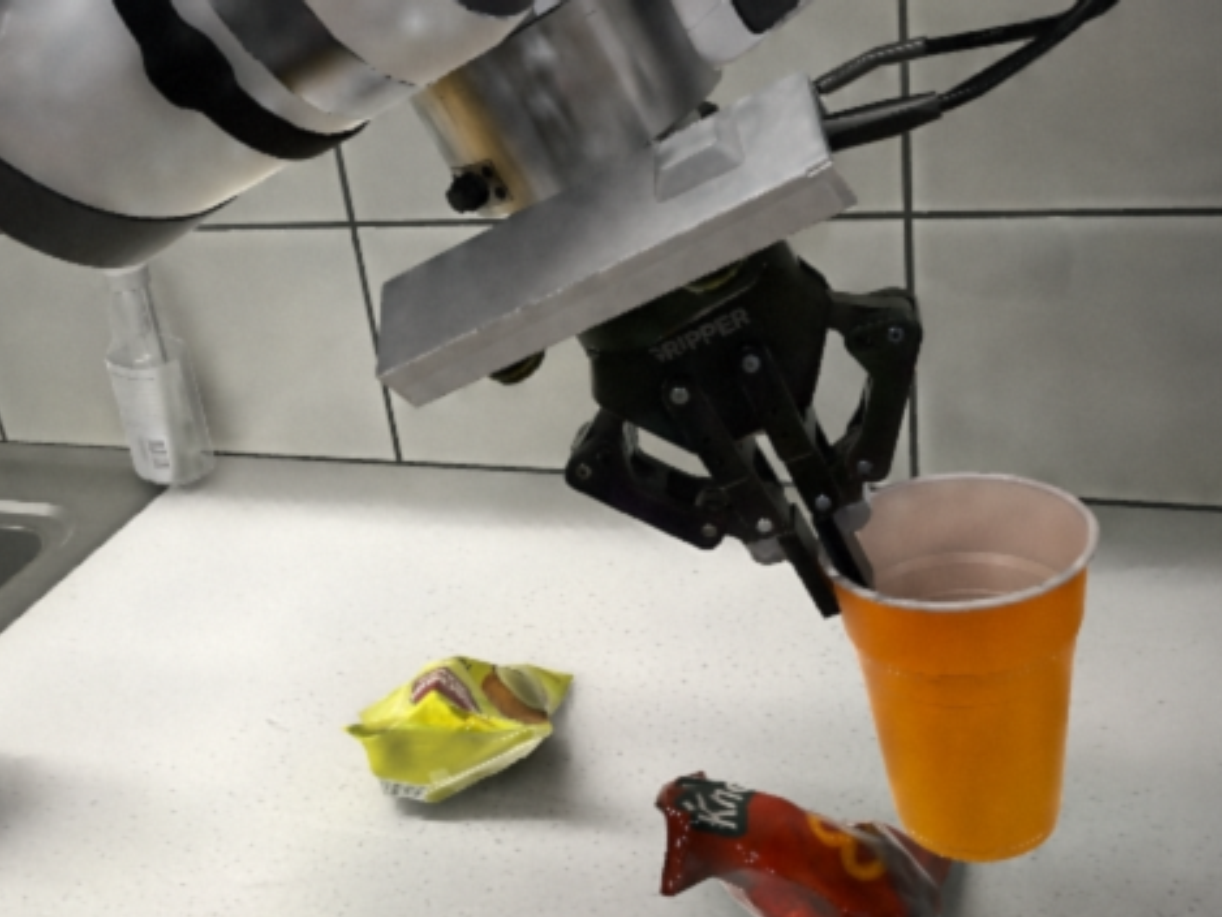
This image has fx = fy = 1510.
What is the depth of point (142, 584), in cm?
110.4
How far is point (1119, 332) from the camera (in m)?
0.95
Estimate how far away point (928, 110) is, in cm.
36.5
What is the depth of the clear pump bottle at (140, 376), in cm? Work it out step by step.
Physical span ≈ 6.8 cm
Opposite edges: (112, 384), (192, 364)
Span in pixels = √((192 - 112)² + (384 - 364)²) = 82 px
Distance from the camera = focal length · physical span / span in pixels = 1510 · 6.8 / 82 = 125.2 cm
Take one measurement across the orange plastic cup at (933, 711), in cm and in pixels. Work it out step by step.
Physical span ≈ 13.5 cm
Opposite edges: (915, 841), (967, 471)
Span in pixels = √((967 - 915)² + (841 - 471)²) = 374 px
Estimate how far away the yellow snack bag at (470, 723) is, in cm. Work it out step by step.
Physical span ≈ 7.1 cm
Opposite edges: (432, 661), (500, 770)
Span in pixels = √((500 - 432)² + (770 - 661)²) = 128 px
Distance from the camera = focal length · physical span / span in pixels = 1510 · 7.1 / 128 = 83.8 cm
